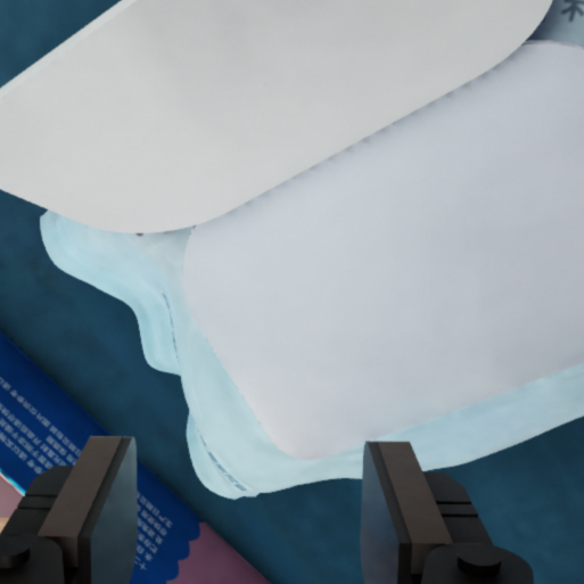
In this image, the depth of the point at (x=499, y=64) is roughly 19.7 cm.
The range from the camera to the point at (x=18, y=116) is 18.1 cm.
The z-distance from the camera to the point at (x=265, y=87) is 18.7 cm.
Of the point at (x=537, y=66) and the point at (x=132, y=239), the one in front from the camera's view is the point at (x=537, y=66).
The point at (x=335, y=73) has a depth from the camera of 18.7 cm.
